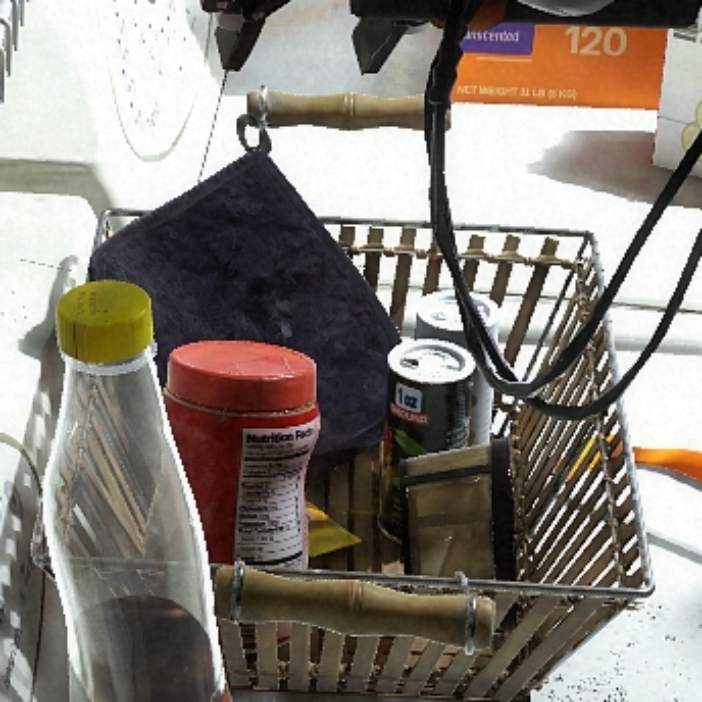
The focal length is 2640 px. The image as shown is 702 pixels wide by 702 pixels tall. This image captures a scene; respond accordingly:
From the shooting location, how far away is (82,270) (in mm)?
1366

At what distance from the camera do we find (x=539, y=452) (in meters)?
1.297

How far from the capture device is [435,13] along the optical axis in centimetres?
92.2

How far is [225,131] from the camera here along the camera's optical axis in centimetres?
167.1

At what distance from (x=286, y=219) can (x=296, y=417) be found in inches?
9.11

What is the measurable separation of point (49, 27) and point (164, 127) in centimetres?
10.5

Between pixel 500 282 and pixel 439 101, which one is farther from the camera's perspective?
pixel 500 282

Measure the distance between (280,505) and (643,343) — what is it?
388 millimetres

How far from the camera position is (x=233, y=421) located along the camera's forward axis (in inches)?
44.18

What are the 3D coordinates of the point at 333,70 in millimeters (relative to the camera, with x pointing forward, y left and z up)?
(1763, 12, 187)

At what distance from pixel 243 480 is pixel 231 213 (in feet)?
0.808

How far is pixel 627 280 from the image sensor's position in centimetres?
150.6

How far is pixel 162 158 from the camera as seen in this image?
60.99 inches

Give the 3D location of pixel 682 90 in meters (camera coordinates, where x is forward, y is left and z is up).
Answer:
(1.623, -0.203, 0.159)

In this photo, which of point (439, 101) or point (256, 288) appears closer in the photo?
point (439, 101)

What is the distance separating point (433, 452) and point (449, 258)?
34.9 centimetres

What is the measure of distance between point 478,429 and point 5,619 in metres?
0.294

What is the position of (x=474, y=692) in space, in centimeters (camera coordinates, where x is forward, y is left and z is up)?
(115.8, -5.4, -15.0)

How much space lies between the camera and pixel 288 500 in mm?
1146

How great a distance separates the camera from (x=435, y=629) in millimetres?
1005
